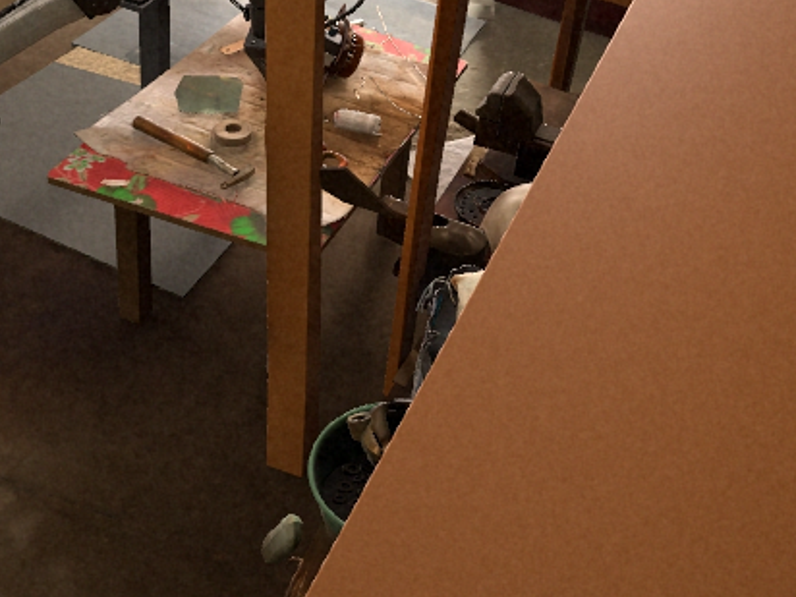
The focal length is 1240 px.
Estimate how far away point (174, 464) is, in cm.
185.2
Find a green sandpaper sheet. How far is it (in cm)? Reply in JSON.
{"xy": [196, 95], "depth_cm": 205.0}
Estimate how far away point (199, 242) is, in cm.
224.8
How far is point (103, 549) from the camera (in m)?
1.716
